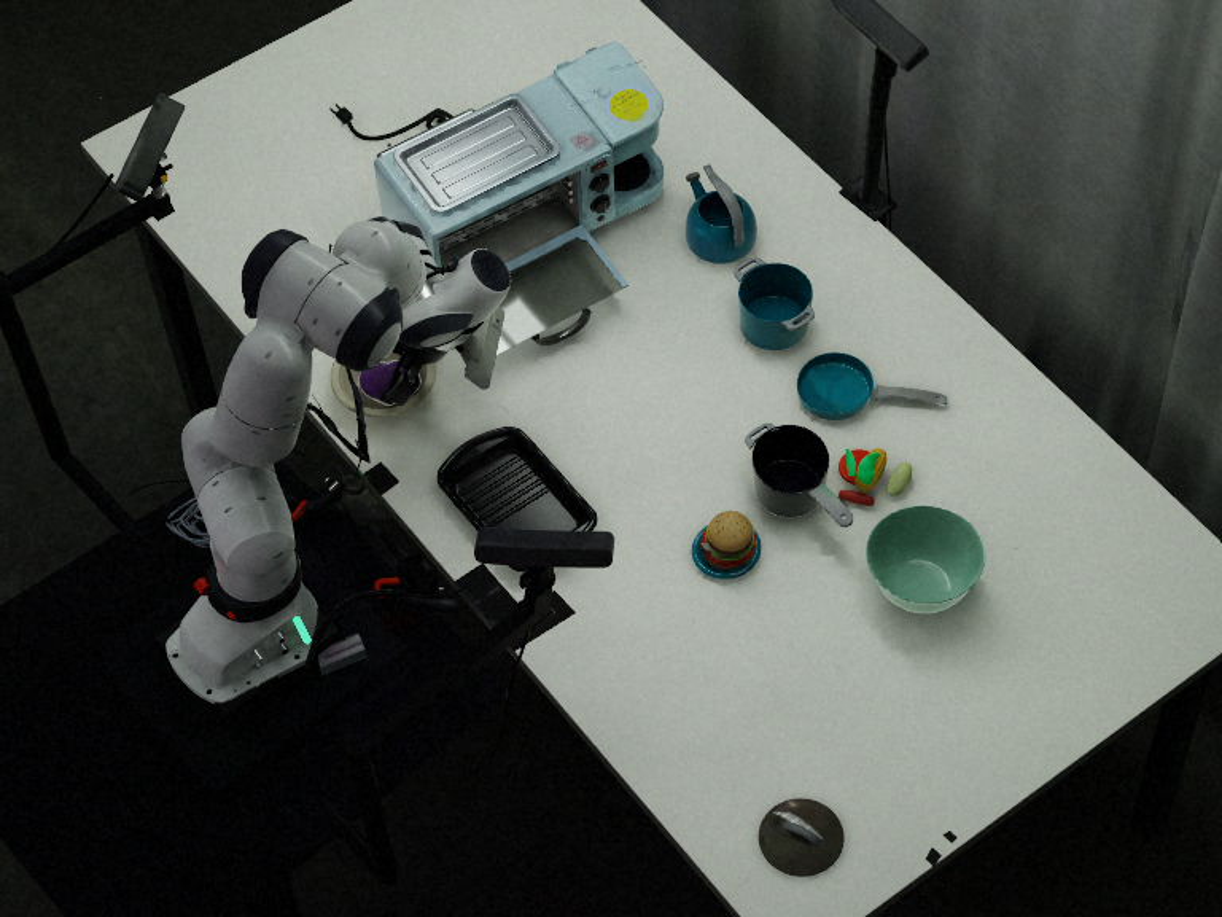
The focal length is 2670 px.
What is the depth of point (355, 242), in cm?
341.1
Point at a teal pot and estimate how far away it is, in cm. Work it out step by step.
Position in the image: (790, 312)
Edges: (771, 262), (779, 349)
Span in pixels = √((779 − 771)² + (349 − 262)²) = 87 px
True span ≈ 13.5 cm
Distance = focal length × true span / span in pixels = 2670 × 13.5 / 87 = 414.3 cm
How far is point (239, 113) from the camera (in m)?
4.395
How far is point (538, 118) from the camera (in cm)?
408.6
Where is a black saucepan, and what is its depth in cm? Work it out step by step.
Position in the image: (802, 484)
Edges: (755, 494), (828, 466)
Span in pixels = √((828 − 755)² + (494 − 466)²) = 78 px
True span ≈ 11.5 cm
Distance = focal length × true span / span in pixels = 2670 × 11.5 / 78 = 393.7 cm
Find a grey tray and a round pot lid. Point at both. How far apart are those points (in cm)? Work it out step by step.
Grey tray: at (486, 161), depth ≈ 405.9 cm
Round pot lid: at (794, 835), depth ≈ 361.4 cm
Offset in the image plane ≈ 105.6 cm
Depth offset = 405.9 − 361.4 = 44.5 cm
Total distance = √(offset in the image plane² + depth offset²) = √(105.6² + 44.5²) = 114.6 cm
